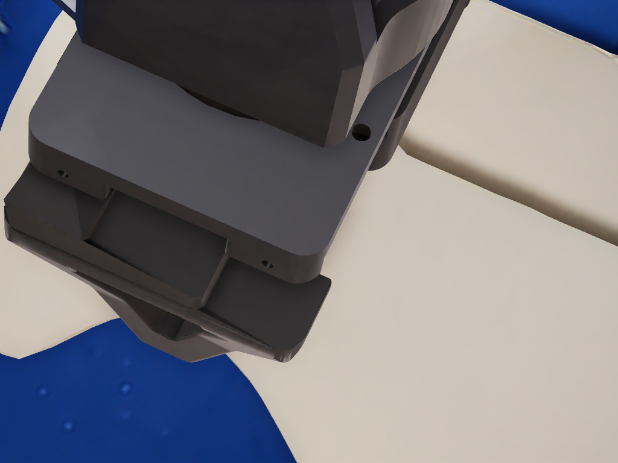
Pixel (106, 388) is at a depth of 60.7 cm.
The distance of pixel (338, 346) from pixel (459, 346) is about 2.9 cm.
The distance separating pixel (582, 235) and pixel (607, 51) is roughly 9.1 cm.
